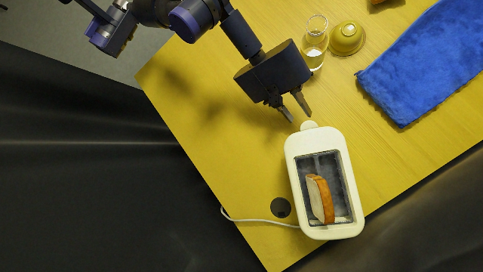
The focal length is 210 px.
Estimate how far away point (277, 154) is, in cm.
59.9
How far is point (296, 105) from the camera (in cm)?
59.1
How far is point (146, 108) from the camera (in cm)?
135.1
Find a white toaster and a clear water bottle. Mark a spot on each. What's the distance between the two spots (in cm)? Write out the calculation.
White toaster: at (299, 147), depth: about 42.8 cm
Clear water bottle: at (311, 50), depth: about 46.5 cm
Offset in the image plane: about 22.0 cm
Depth offset = 46.5 - 42.8 = 3.7 cm
Straight-line distance = sqrt(offset in the image plane^2 + depth offset^2) = sqrt(22.0^2 + 3.7^2) = 22.3 cm
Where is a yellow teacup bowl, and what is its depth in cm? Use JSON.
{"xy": [346, 41], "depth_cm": 51.6}
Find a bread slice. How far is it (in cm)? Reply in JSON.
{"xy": [321, 205], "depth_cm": 37.1}
